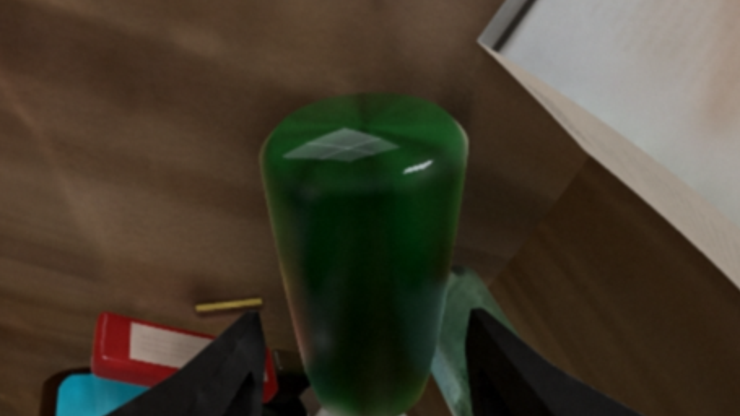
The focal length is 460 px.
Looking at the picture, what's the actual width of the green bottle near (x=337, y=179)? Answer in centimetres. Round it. 4 cm, roughly.
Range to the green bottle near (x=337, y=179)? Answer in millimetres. It's 84 mm away.
